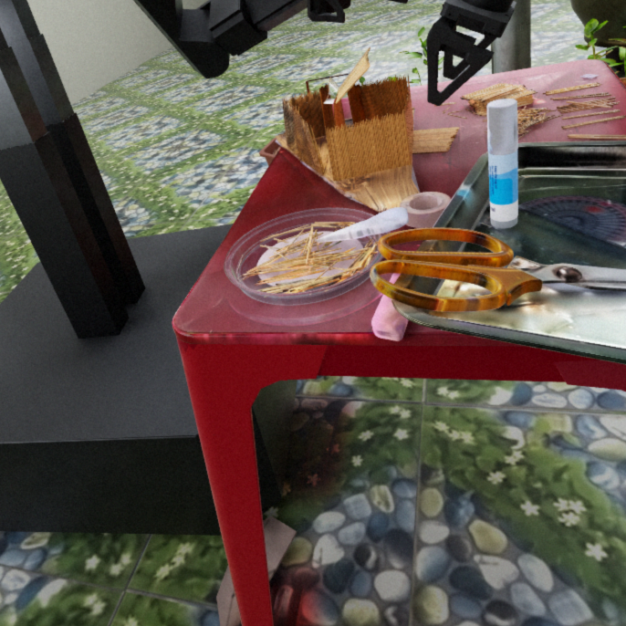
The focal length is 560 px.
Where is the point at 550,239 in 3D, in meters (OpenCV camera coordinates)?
(0.189, -0.061, 0.477)

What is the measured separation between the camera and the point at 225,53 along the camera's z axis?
1048mm

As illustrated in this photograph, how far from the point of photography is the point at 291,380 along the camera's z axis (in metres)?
1.03

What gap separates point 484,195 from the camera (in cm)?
54.9

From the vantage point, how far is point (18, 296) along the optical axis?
44.09 inches

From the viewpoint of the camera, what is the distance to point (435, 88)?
61.9 cm

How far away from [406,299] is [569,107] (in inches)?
17.91

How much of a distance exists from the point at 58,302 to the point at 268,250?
0.70 m

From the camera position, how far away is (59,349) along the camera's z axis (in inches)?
36.70

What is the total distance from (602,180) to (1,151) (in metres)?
0.74

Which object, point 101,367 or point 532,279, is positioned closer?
point 532,279

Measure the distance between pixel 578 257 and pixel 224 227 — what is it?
0.86m

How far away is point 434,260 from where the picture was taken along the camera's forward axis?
0.43 m

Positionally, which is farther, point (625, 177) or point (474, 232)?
point (625, 177)

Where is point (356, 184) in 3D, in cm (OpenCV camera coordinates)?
(4.7, -14.5, 62.8)

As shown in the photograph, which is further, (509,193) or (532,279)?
(509,193)

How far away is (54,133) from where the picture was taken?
81.8 cm
